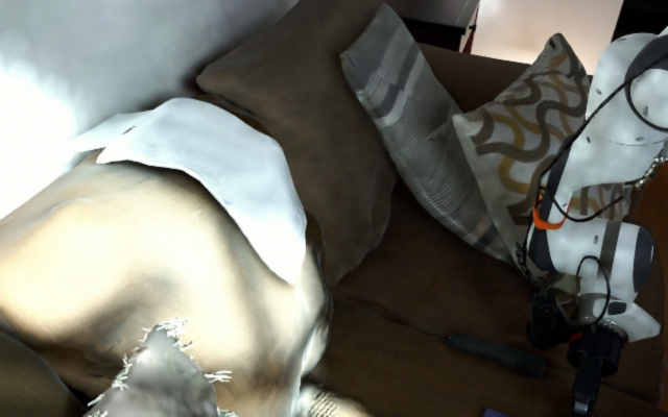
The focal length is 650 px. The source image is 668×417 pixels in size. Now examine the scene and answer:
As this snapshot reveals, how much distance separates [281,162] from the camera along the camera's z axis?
40.40 inches

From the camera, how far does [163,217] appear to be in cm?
84.3

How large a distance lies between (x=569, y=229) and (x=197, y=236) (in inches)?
21.91

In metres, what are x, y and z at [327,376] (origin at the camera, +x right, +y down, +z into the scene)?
(-0.012, 0.292, 1.120)

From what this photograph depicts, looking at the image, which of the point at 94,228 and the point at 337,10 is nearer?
the point at 94,228

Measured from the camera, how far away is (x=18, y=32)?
881mm

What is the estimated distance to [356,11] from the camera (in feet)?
4.737

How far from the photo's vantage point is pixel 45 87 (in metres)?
0.955

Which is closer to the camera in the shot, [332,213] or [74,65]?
[74,65]

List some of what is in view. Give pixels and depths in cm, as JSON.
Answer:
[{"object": "white cloth", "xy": [218, 164], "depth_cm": 94.7}, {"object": "dark remote", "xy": [515, 362], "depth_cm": 113.5}]

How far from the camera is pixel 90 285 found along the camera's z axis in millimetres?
729

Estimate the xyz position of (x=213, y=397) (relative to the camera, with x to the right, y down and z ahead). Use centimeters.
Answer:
(-13.7, 21.6, 73.6)

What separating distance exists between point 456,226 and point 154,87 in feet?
2.199

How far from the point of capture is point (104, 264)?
29.59 inches

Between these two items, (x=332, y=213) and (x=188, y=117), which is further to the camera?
(x=332, y=213)

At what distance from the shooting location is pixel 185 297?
812 millimetres

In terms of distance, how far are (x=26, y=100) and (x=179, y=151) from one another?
0.227 meters

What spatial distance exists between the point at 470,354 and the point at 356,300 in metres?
0.253
